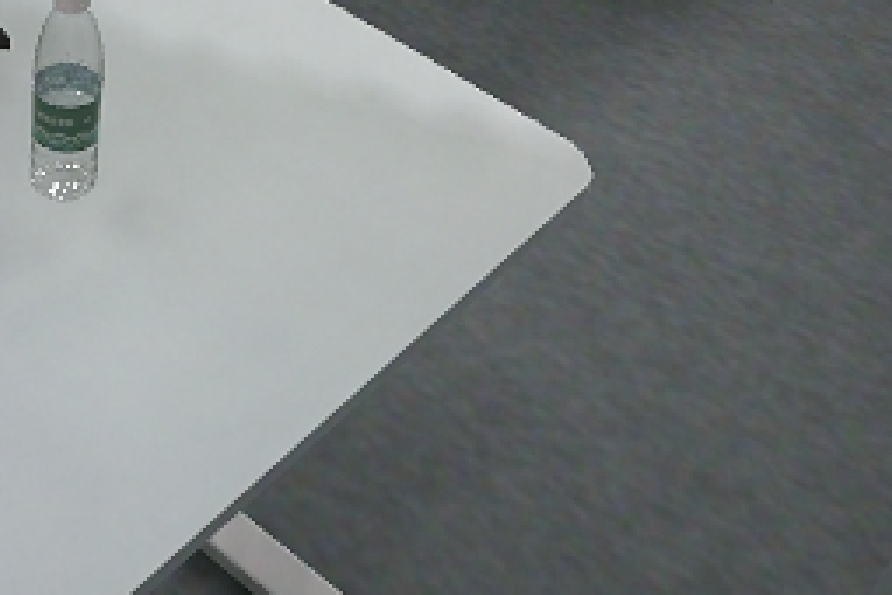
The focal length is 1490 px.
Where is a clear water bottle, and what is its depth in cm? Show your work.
Location: (68, 40)
Opposite edges: (32, 103), (101, 103)
Span in the image = 101 − 32 = 69 px
Physical span ≈ 6.1 cm
Depth = focal length × physical span ÷ span in the image = 1490 × 6.1 ÷ 69 = 131.7 cm
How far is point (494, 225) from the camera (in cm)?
144.0
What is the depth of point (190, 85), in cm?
155.1
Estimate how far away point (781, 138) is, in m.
2.773
